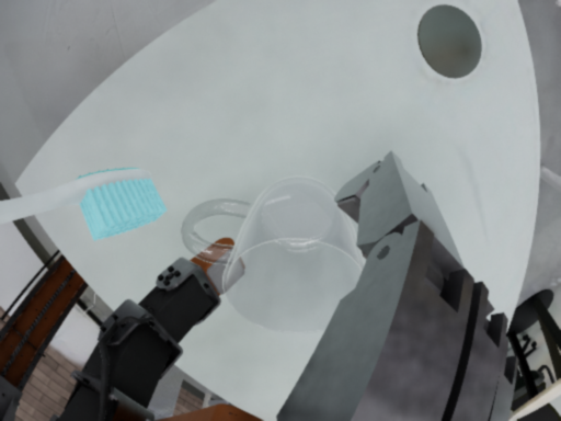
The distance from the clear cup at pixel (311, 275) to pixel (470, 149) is 179 mm.
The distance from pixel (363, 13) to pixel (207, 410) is 239 mm.
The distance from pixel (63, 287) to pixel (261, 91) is 880 mm.
